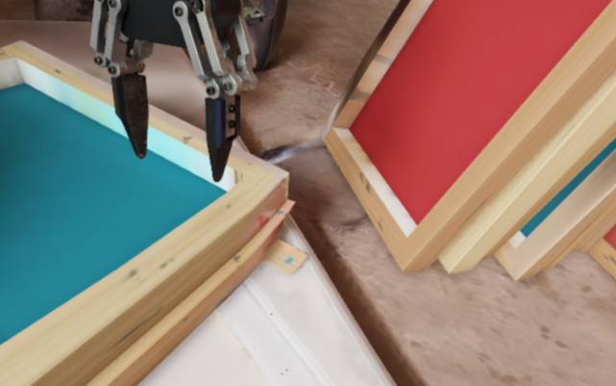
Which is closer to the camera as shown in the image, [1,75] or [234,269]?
[234,269]

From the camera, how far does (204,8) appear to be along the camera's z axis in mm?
234

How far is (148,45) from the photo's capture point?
0.302m

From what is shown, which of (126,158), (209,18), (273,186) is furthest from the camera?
(126,158)

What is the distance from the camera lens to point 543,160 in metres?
0.493

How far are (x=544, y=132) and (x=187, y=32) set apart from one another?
0.385m

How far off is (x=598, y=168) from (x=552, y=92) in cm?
14.9

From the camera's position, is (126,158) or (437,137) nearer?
(126,158)

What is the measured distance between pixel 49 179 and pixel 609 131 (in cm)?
59.7

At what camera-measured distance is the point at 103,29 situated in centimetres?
27.9

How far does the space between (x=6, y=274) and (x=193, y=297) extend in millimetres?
144

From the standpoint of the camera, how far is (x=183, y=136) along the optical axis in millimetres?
469

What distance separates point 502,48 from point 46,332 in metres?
0.557

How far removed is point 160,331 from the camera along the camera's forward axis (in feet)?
1.078

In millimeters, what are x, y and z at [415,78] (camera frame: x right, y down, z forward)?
(161, -172, 661)

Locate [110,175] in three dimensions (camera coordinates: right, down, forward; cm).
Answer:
(-20.4, -1.8, 44.6)

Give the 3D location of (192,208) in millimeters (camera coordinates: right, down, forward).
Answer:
(-115, 15, 430)

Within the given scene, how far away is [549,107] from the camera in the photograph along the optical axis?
0.441 metres

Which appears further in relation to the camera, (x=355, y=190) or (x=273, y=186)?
(x=355, y=190)

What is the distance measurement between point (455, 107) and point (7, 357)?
54.5 centimetres

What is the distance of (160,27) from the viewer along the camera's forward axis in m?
0.260

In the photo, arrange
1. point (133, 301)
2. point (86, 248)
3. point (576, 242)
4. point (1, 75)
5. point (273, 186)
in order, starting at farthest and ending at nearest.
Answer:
1. point (576, 242)
2. point (1, 75)
3. point (273, 186)
4. point (86, 248)
5. point (133, 301)

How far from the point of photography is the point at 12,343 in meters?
0.262
